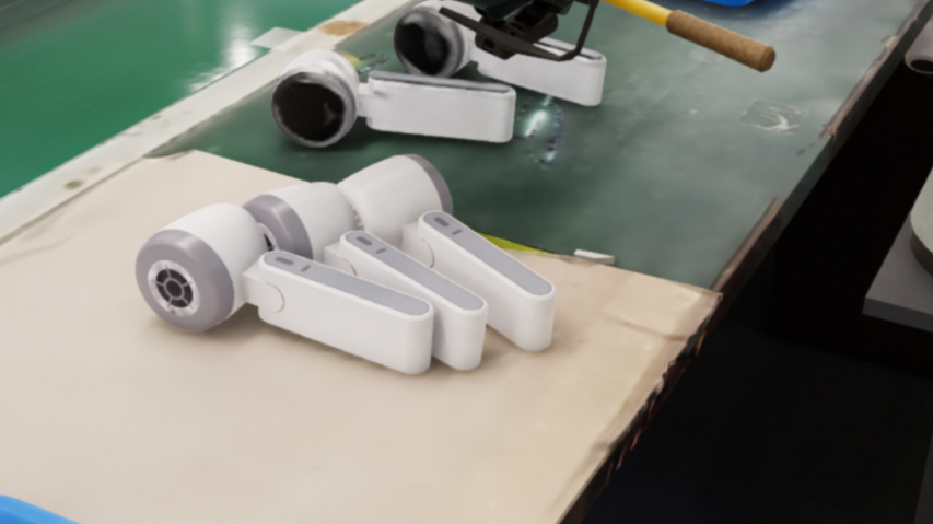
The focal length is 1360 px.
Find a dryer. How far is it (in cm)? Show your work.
Location: (292, 290)
Edges: (138, 253), (434, 311)
Apparent size = sqrt((434 - 138)**2 + (311 - 253)**2) = 302 px
Physical size ~ 16.7 cm
Distance from the camera = focal length * physical size / apparent size = 1360 * 16.7 / 302 = 75.2 cm
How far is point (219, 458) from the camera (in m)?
0.67
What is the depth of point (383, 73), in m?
0.97
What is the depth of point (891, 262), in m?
0.87
